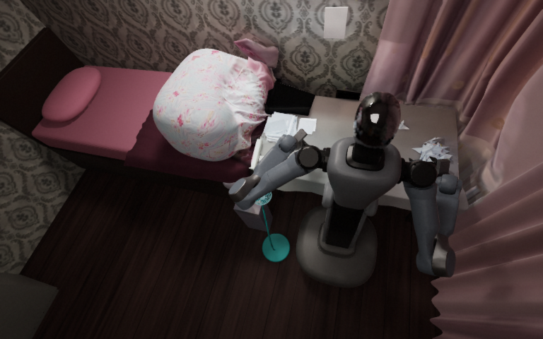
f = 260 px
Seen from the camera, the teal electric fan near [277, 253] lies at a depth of 2.07 m.
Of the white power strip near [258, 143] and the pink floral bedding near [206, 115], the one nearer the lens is the pink floral bedding.
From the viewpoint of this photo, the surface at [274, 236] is 2.14 m away.
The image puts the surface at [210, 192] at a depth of 2.27 m.
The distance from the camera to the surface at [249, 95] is 1.63 m.
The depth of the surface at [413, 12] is 1.23 m.
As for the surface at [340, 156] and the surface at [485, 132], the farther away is the surface at [485, 132].
